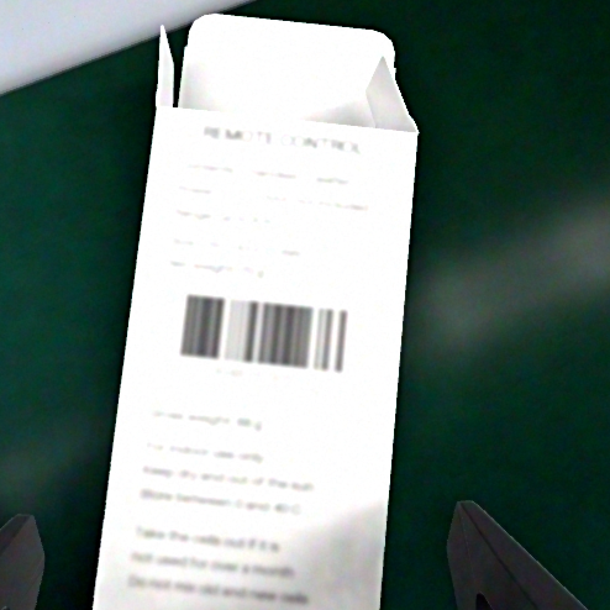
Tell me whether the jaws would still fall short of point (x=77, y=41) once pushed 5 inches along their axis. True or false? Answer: false
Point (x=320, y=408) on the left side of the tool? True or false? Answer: false
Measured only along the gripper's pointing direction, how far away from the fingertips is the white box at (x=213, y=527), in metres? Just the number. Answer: 0.008
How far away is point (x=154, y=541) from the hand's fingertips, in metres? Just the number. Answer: 0.024
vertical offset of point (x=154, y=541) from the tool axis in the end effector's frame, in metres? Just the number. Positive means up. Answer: -0.012
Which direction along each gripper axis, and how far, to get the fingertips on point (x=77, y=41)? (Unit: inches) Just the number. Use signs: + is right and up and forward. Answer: -1.9, 3.0, 4.0
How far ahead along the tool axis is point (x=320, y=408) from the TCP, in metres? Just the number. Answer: 0.023
